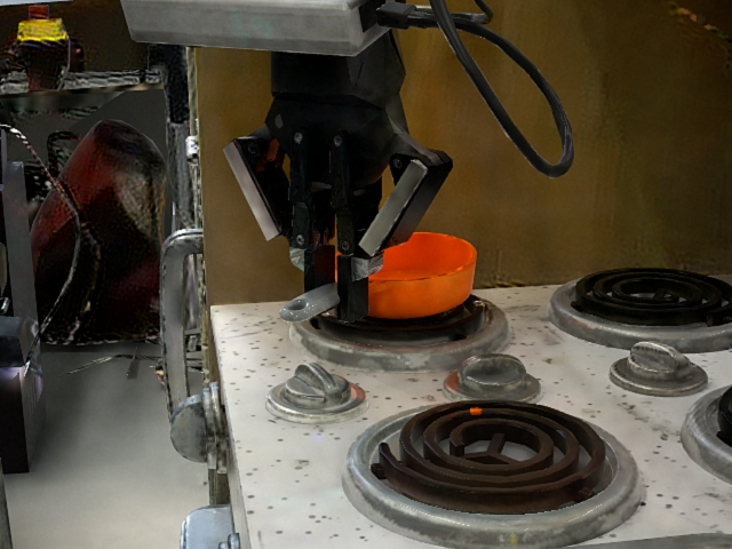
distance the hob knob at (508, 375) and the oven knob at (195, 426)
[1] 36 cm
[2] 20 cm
2
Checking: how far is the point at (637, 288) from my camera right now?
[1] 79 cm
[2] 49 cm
1
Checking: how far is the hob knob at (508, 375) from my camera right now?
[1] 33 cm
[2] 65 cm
2
